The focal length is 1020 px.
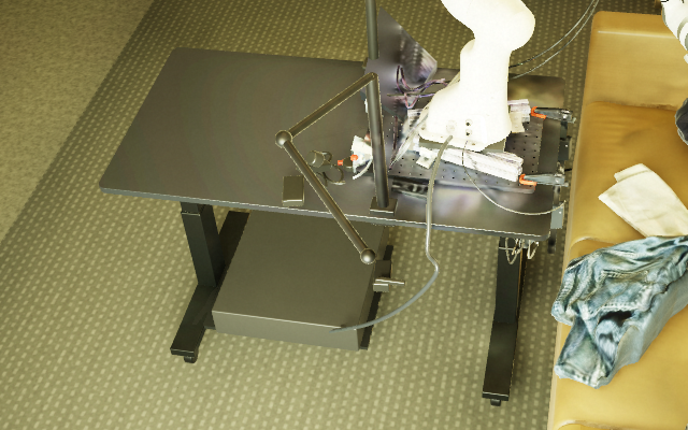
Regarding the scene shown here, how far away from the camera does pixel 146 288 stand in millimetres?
3217

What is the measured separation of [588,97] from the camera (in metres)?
3.090

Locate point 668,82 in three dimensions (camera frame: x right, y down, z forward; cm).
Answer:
(94.9, -38.9, 298.8)

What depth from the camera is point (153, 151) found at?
2594 mm

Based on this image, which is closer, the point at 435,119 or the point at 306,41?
the point at 435,119

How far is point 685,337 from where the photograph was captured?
2.399m

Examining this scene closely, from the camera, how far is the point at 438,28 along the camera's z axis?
162.47 inches

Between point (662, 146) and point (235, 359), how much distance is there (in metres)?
1.366

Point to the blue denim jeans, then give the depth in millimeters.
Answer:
[593,294], 2423 millimeters

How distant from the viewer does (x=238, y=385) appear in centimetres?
292.5

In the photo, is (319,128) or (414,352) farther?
(414,352)

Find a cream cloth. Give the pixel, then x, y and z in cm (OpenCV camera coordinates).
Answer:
[630, 196], at (76.6, -5.0, 273.1)

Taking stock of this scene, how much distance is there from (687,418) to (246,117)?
1.300m

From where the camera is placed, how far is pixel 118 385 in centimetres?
295.4

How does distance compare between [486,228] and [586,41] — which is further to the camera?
[586,41]

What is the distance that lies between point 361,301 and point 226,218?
64.0 centimetres

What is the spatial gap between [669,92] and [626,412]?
3.725ft

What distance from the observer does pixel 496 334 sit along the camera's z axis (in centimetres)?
286.4

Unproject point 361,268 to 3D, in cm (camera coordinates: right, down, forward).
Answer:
(5.1, 15.4, 294.7)
